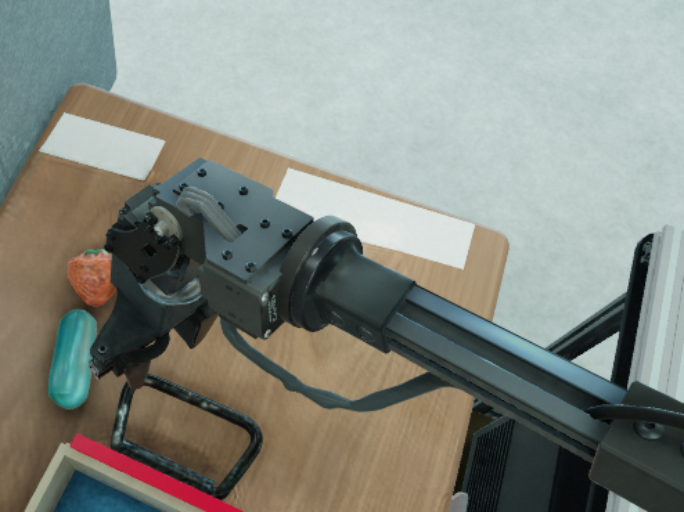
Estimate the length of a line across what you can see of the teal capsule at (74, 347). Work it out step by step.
True size ~ 7.0 cm
Opposite edges: (64, 408), (81, 310)
Apparent size = sqrt((81 - 64)**2 + (408 - 310)**2) = 99 px
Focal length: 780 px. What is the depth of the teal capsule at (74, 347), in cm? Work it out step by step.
Depth = focal length * true size / apparent size = 780 * 7.0 / 99 = 55.2 cm
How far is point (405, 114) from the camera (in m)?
1.499
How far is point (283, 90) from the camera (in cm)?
150.5
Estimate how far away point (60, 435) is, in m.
0.551
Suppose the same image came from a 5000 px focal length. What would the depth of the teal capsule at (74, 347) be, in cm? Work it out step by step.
Depth = focal length * true size / apparent size = 5000 * 7.0 / 99 = 353.5 cm
